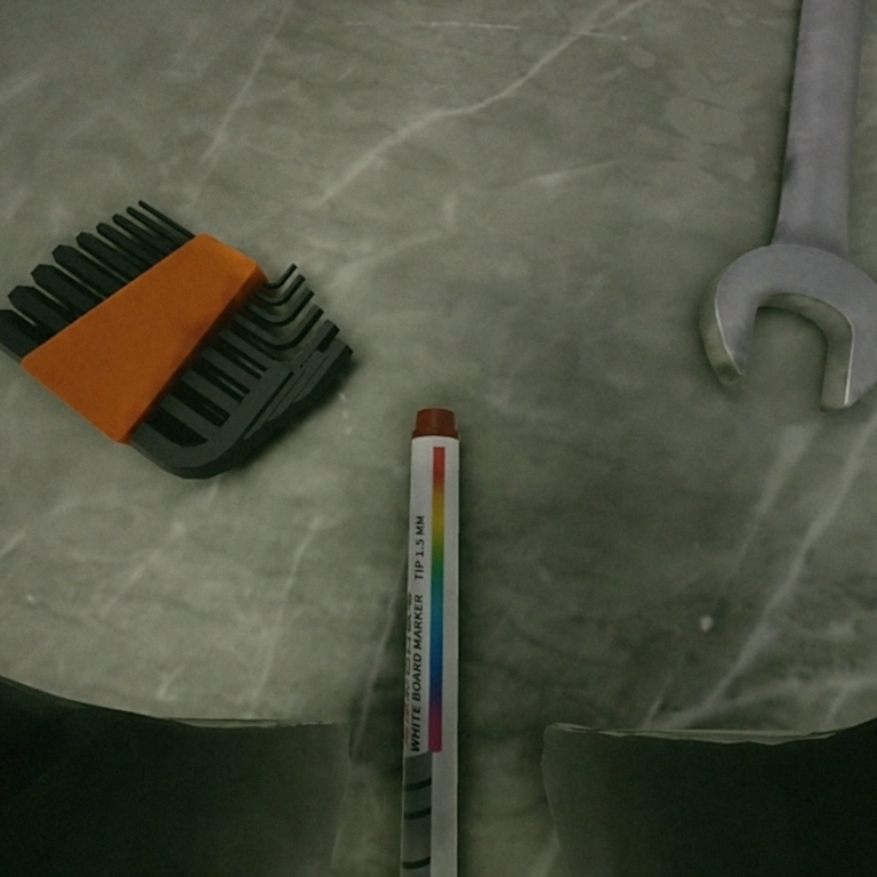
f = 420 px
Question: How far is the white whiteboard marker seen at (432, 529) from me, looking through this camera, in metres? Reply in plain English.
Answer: The z-distance from the camera to the white whiteboard marker seen at (432, 529) is 0.08 metres.

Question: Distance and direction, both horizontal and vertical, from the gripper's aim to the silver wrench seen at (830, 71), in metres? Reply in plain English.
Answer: To center the silver wrench seen at (830, 71) on the tool axis, the gripper moves 0.10 metres to the right and 0.14 metres up.

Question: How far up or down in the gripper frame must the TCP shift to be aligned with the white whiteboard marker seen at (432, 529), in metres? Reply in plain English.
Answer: The up/down offset of the white whiteboard marker seen at (432, 529) from the tool axis, in the gripper frame, is 0.03 metres up.

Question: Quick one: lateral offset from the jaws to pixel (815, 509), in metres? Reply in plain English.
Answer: With respect to the gripper tips, the lateral displacement of pixel (815, 509) is 0.08 metres to the right.

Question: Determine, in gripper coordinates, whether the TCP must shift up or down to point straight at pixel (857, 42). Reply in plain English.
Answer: In the gripper's own frame, the vertical direction toward pixel (857, 42) is up.

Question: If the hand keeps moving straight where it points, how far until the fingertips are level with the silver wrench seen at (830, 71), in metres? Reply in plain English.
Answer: The axial distance from the jaws to the silver wrench seen at (830, 71) is 0.05 metres.

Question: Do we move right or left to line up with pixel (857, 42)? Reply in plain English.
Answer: To bring the tool in line with pixel (857, 42), nudge it right.

